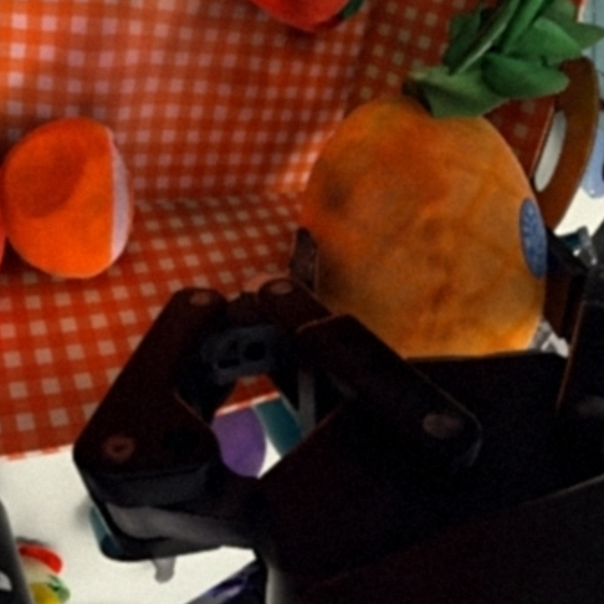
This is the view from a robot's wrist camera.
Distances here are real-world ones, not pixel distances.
Prompt: Let me check the distance from point column 170, row 343 to point column 543, row 249.
Response: 4 inches.

Prompt: Which is closer to where the photo was taken from, point column 163, row 98 or point column 339, row 105?
Response: Point column 163, row 98.

Prompt: Work out which of point column 446, row 386 and point column 586, row 116 is closer to the camera.
Response: Point column 446, row 386.

Prompt: How far away from the viewer does point column 170, row 343 sit?
Response: 4 inches.

Prompt: Range to point column 597, row 168?
Response: 15 inches.

Prompt: Is point column 543, row 249 more than 10 inches from where the picture was taken? Write 1 for yes and 0 for no.
Response: 0

Prompt: Please determine how far apart point column 586, row 116 and point column 339, row 105 are.
Response: 5 inches.

